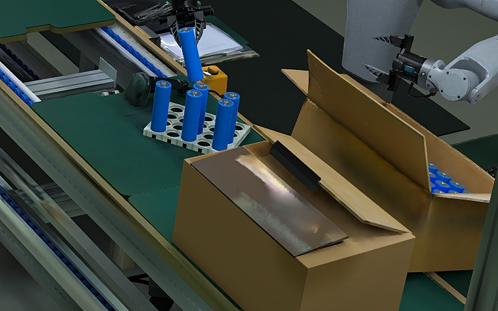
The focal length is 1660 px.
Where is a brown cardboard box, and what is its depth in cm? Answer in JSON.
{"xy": [252, 241], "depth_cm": 357.9}
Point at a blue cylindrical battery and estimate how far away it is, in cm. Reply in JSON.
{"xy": [161, 105], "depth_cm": 422.2}
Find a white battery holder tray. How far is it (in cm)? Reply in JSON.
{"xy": [150, 132], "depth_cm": 426.2}
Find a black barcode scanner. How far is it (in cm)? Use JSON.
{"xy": [138, 97], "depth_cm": 438.5}
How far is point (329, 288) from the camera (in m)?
3.502
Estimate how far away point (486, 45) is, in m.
3.997
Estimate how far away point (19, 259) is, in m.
4.544
